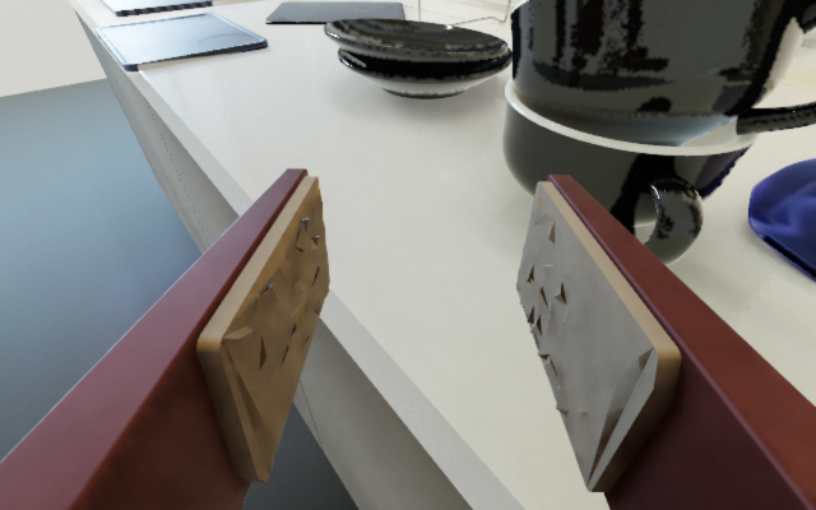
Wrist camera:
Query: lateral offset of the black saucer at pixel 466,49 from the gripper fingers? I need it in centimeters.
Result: About 4.3 cm to the right, I think.
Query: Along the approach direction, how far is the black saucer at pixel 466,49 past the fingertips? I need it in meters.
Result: Roughly 0.338 m ahead of the tips.
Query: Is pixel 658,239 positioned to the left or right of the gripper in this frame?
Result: Pretty sure it's right.
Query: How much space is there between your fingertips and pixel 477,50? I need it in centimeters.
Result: About 33.2 cm straight-line.
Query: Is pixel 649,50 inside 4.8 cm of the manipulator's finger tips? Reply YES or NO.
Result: NO
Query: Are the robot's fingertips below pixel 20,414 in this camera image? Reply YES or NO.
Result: NO.
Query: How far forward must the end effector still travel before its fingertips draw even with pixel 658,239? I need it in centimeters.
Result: Something like 5.4 cm.
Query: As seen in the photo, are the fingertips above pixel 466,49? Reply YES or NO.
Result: NO.
